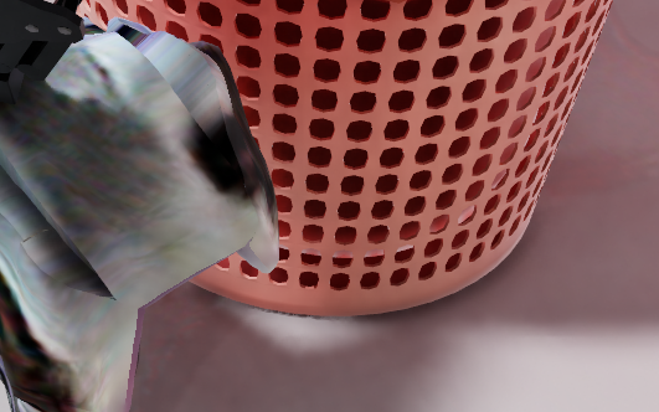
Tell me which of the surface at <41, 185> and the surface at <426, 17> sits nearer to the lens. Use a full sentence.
Comparing how far the surface at <41, 185> and the surface at <426, 17> are from the camera, the nearer is the surface at <41, 185>.
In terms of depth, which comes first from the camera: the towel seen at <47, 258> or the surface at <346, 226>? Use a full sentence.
Measured from the camera, the closer of the towel seen at <47, 258> and the surface at <346, 226> is the towel seen at <47, 258>.
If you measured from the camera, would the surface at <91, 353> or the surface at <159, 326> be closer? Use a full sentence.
Comparing the surface at <91, 353> with the surface at <159, 326>, the nearer to the camera is the surface at <91, 353>.
